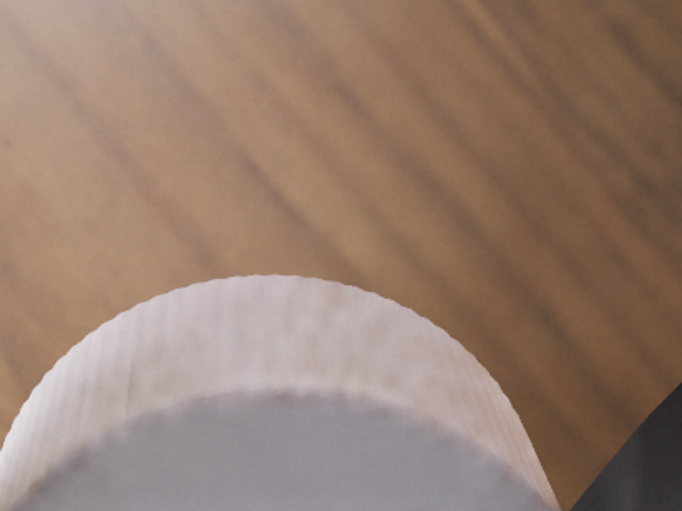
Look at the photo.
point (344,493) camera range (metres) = 0.082
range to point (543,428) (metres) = 0.198
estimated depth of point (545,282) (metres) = 0.191
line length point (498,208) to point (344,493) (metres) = 0.109
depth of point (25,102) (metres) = 0.180
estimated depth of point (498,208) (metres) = 0.188
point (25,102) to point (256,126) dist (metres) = 0.028
